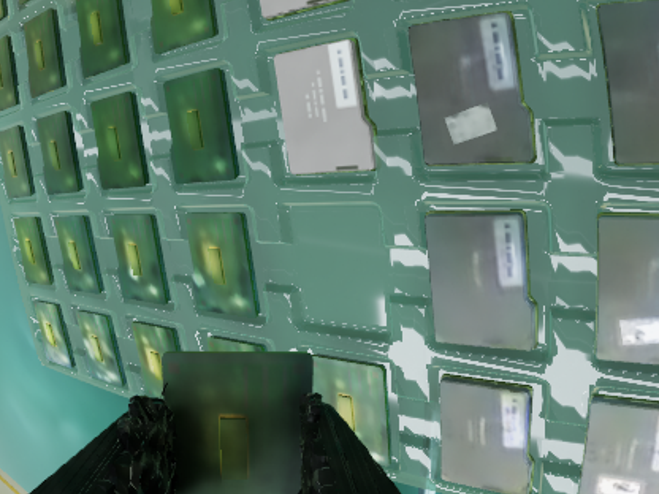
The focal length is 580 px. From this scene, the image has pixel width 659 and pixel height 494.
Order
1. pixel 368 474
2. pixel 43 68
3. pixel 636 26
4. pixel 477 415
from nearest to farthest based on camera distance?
pixel 368 474
pixel 636 26
pixel 477 415
pixel 43 68

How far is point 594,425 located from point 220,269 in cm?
10.8

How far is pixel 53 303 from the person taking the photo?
236mm

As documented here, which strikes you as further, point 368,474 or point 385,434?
point 385,434

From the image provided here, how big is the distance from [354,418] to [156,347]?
0.081 metres

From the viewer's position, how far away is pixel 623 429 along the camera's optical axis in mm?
110

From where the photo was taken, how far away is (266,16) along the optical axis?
0.436 feet

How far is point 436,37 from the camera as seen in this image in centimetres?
11.2

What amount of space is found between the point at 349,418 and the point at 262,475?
68mm

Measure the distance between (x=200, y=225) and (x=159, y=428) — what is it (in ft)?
0.318

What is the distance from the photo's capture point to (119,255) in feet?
0.631

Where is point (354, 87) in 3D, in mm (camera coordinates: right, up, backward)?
(6, 35, -126)

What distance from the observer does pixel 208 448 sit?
0.281 feet

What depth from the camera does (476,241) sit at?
0.120 meters

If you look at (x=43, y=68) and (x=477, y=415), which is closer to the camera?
(x=477, y=415)

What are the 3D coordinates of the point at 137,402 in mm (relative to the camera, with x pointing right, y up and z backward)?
(-25, -20, -70)

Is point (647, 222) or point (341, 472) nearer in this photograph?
point (341, 472)

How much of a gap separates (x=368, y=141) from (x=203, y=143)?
52mm

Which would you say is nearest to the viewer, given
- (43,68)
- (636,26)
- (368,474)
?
(368,474)

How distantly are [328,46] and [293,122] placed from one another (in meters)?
0.021

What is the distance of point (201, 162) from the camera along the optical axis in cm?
15.8

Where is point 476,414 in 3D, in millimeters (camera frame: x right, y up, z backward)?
(35, -39, -130)

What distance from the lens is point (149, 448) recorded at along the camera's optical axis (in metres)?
0.070
